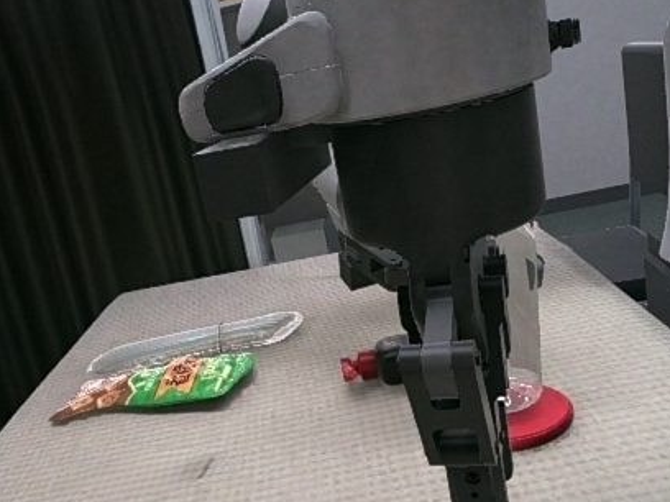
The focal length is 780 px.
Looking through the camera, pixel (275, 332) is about 833 millimetres away.
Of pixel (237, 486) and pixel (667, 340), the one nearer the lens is pixel (237, 486).
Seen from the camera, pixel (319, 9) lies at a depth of 261 millimetres.
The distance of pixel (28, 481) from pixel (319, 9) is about 506 millimetres.
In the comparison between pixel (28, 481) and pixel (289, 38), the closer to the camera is pixel (289, 38).
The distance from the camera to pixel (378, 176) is 275 millimetres.
